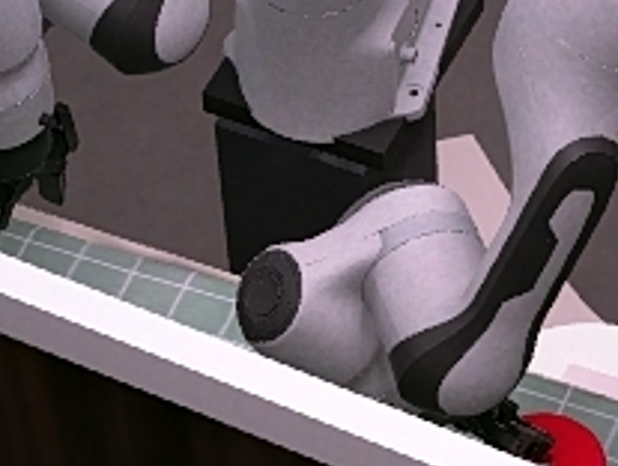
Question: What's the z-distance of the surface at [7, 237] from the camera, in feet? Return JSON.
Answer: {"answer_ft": 11.6}

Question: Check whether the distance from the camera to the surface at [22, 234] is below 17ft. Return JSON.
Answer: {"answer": true}

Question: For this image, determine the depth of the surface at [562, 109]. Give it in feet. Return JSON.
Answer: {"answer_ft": 9.5}

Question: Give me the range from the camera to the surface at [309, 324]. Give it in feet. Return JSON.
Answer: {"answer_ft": 9.9}

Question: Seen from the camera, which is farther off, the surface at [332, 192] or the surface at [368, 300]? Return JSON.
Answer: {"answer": "surface at [332, 192]"}

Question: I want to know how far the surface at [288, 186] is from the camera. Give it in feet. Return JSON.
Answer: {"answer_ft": 11.9}

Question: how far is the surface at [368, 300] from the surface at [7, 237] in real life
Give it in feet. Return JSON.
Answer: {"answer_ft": 1.9}

